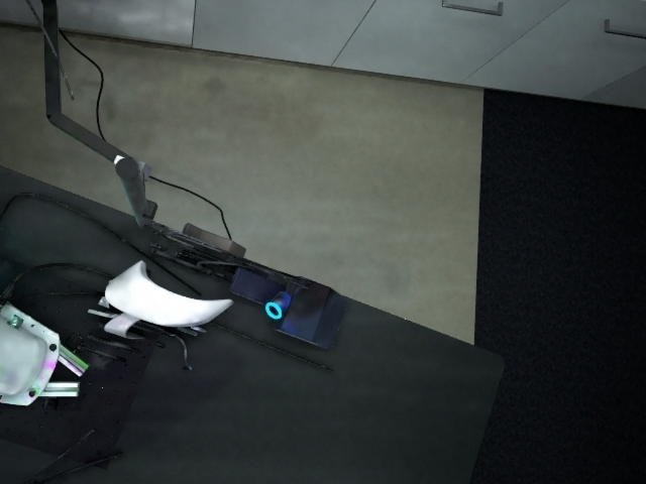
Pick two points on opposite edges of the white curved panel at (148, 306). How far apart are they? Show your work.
Actual size ≈ 20.4 cm
Edges: (106, 288), (206, 332)
Size in the image = √((206 - 106)² + (332 - 288)²) = 109 px
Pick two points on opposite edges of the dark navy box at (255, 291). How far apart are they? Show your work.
Actual size ≈ 4.9 cm
Edges: (252, 300), (262, 276)
Size in the image = √((262 - 252)² + (300 - 276)²) = 26 px
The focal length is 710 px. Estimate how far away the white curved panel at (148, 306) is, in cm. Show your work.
Depth = focal length × actual size / size in the image = 710 × 20.4 / 109 = 132.9 cm
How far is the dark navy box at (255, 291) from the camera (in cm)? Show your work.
Depth = focal length × actual size / size in the image = 710 × 4.9 / 26 = 133.8 cm
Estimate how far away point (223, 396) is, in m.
1.386
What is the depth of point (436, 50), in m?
2.210
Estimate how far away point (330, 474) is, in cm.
141.6
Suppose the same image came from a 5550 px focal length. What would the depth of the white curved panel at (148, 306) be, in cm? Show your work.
Depth = focal length × actual size / size in the image = 5550 × 20.4 / 109 = 1038.7 cm
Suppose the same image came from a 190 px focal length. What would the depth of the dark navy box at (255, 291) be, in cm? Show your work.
Depth = focal length × actual size / size in the image = 190 × 4.9 / 26 = 35.8 cm
